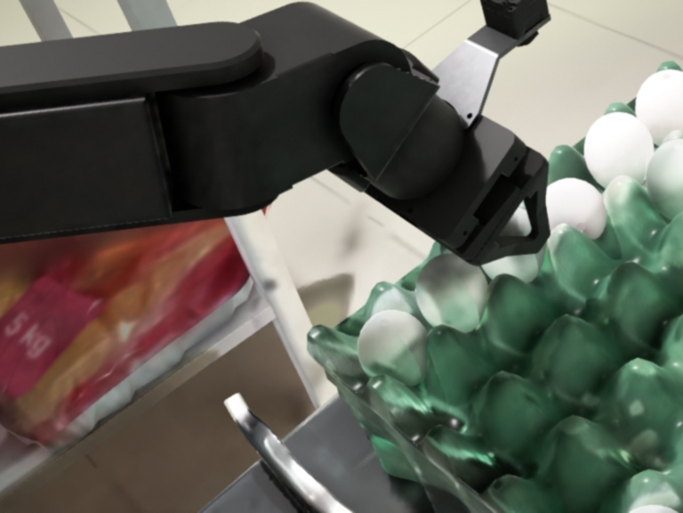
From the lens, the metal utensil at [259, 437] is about 28 inches away.
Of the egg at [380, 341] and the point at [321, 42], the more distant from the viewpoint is the egg at [380, 341].
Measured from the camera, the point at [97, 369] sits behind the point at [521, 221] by 31 inches.
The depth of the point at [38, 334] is 60 inches.
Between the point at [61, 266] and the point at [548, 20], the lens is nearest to the point at [548, 20].
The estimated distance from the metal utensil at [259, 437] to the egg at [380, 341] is 5 inches.
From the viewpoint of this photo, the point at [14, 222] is 20 inches away.
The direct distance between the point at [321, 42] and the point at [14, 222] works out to 6 inches.
